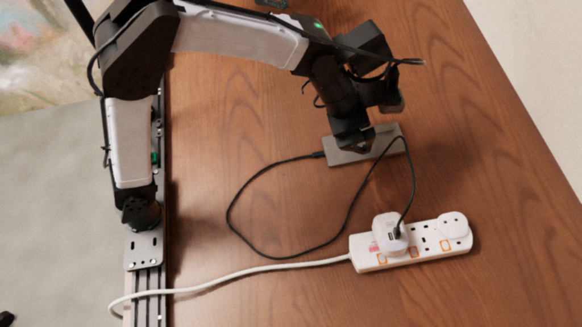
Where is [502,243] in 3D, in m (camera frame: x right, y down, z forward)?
(0.363, 0.138, 0.738)

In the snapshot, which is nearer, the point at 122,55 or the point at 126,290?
the point at 122,55

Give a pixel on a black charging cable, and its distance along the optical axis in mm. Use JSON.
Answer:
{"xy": [368, 173], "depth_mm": 821}

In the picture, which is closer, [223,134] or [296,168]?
[296,168]

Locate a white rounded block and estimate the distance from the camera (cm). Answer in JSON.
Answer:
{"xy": [457, 226], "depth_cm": 73.3}

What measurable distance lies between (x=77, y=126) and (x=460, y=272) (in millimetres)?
1806

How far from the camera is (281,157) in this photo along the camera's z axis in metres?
0.878

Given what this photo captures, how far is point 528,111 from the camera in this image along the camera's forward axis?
0.866 meters

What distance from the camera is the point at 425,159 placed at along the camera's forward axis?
0.839m

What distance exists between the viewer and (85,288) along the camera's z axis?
156.0 centimetres

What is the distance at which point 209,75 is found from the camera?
1019mm

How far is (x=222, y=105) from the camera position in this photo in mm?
967

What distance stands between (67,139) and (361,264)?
1.668 meters

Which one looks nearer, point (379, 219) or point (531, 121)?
point (379, 219)

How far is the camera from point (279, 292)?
0.737m

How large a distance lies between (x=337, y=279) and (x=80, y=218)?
4.394 ft

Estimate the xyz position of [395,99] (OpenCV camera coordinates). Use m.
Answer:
(0.173, -0.107, 0.713)

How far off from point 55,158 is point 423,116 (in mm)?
1637

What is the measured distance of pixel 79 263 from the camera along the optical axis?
1614 mm

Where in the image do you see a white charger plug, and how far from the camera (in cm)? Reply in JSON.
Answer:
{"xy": [395, 250], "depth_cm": 69.8}

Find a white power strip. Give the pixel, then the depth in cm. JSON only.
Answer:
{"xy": [368, 257], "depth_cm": 72.7}
